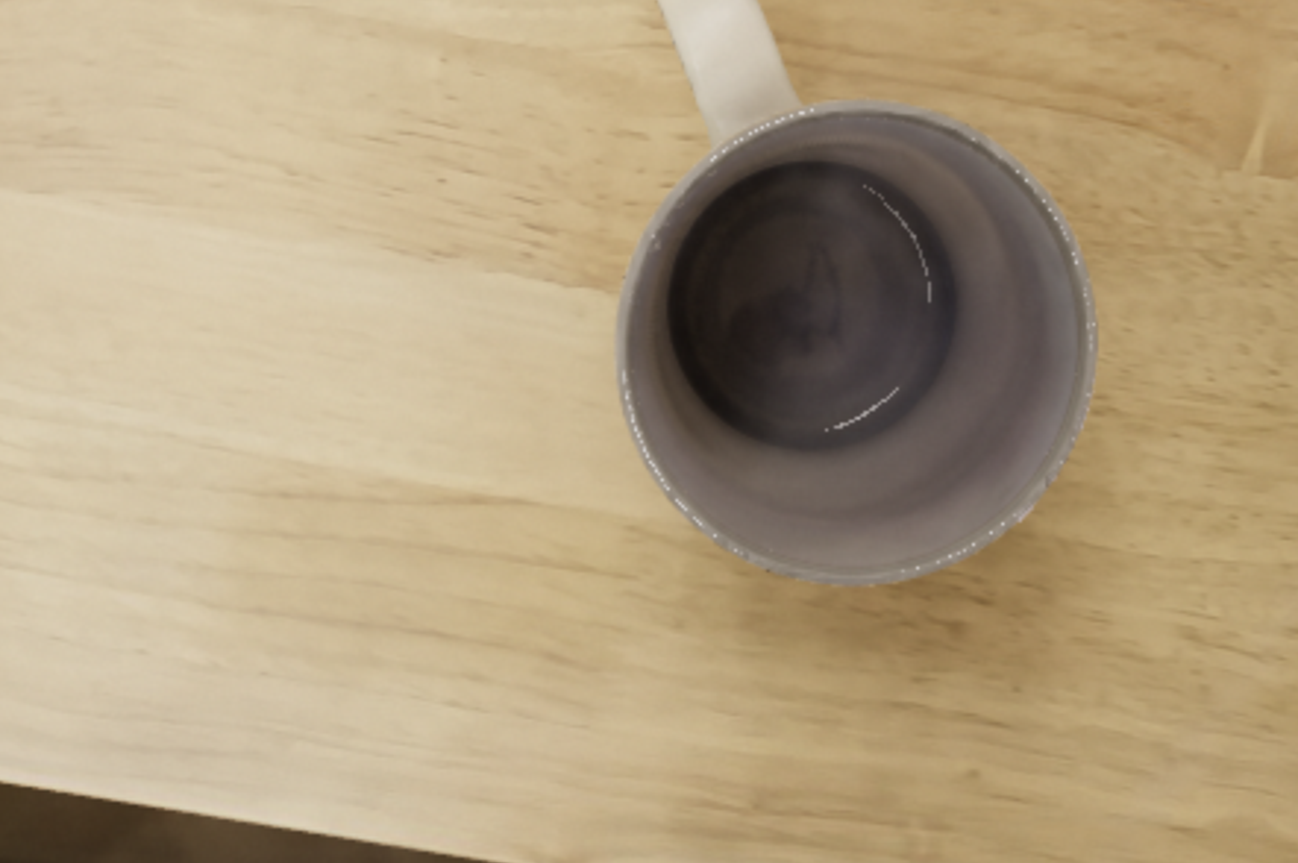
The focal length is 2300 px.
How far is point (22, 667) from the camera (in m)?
0.537
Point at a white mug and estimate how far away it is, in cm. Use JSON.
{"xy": [832, 356], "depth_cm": 51.6}
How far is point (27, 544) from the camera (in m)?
0.532
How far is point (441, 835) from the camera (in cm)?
54.3
